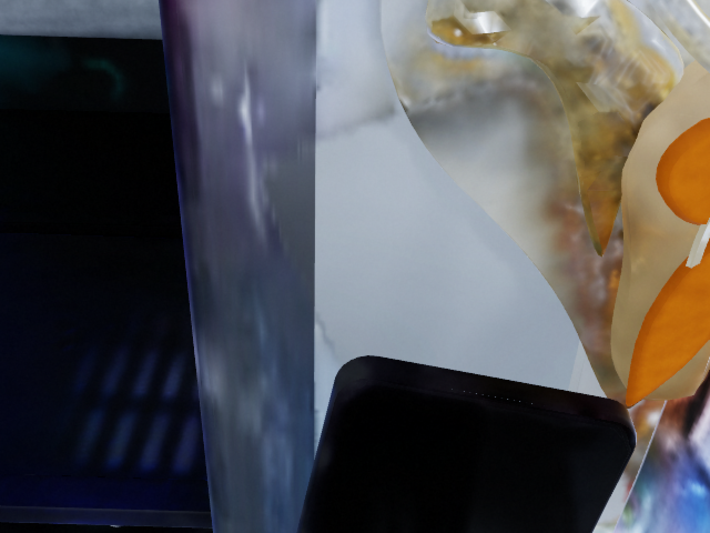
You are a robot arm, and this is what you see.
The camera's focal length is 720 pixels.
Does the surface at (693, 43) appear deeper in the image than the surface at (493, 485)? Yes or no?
No

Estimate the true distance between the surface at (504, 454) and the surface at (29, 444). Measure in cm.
33.6 centimeters

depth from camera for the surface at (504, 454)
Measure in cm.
16.7 centimeters

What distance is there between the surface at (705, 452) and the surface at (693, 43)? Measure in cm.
12.1 centimeters

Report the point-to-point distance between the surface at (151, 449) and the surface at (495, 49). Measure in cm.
32.9 centimeters

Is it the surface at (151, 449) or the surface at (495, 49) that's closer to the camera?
The surface at (495, 49)

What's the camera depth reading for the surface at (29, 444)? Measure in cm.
41.3 centimeters

